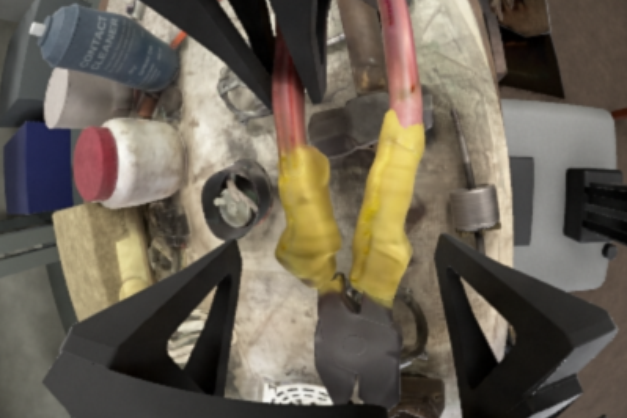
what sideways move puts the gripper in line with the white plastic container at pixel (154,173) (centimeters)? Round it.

Left by 19 centimeters

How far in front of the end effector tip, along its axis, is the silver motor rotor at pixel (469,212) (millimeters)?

About 84 millimeters

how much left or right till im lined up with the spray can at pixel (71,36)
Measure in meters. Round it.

Left by 0.24 meters

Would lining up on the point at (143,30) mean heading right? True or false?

False

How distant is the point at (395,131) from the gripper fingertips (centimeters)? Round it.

About 5 centimeters

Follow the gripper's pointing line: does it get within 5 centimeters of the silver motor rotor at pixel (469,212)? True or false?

False

